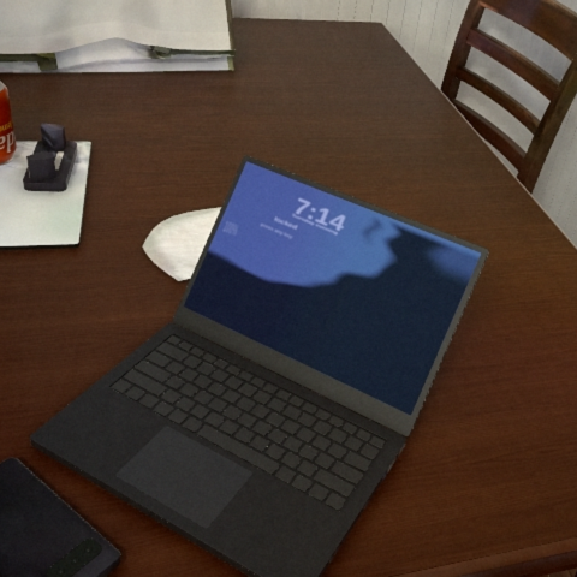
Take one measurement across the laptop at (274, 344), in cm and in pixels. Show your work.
True span ≈ 40.8 cm
Endpoints: (166, 526), (361, 200)
Apparent span = sqrt((361 - 166)^2 + (526 - 200)^2) = 380 px
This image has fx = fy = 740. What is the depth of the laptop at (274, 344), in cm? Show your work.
Distance = focal length * true span / apparent span = 740 * 40.8 / 380 = 79.5 cm
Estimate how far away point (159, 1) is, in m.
1.491
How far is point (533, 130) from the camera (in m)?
1.679
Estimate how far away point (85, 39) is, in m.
1.410
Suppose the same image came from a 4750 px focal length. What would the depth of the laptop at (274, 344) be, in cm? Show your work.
Distance = focal length * true span / apparent span = 4750 * 40.8 / 380 = 510.0 cm
